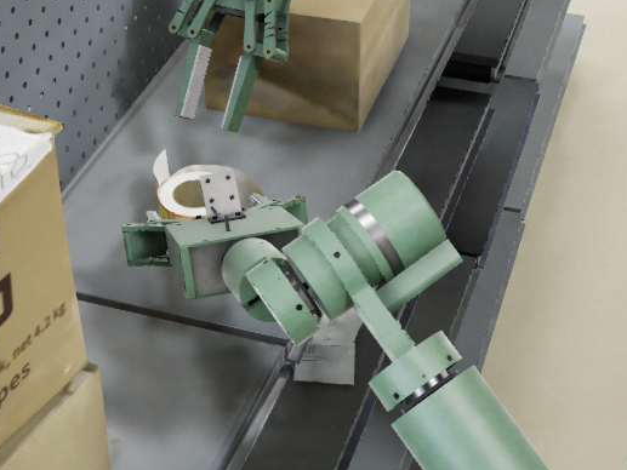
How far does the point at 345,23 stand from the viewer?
49.46 inches

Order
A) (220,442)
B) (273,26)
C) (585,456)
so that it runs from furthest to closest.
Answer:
(585,456), (273,26), (220,442)

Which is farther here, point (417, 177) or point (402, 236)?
point (417, 177)

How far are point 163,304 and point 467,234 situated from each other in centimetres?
111.4

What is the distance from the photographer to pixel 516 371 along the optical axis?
2556 millimetres

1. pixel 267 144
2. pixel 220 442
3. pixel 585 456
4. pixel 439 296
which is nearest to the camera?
pixel 220 442

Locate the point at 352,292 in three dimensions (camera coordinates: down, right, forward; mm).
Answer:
(35, 23, 792)

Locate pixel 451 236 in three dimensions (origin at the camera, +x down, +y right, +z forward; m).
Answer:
(0.003, 0.229, 2.161)

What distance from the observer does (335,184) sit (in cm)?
125.8

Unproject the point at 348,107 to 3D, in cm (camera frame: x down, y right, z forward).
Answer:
(-12.8, 3.5, 131.2)

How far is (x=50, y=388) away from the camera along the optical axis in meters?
0.81

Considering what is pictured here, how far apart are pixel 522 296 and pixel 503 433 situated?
6.523 feet

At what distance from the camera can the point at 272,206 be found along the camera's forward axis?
1064mm

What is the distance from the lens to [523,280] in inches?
109.13

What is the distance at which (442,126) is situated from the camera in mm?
1862

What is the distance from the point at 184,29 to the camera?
1.20 metres

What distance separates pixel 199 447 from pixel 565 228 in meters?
2.04

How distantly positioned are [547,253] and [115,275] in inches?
71.71

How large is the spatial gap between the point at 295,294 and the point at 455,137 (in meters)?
1.09

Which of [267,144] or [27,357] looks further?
[267,144]

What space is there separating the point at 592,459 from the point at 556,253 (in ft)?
1.95

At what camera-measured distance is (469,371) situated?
78.4 cm

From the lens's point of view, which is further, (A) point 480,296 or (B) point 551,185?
(B) point 551,185
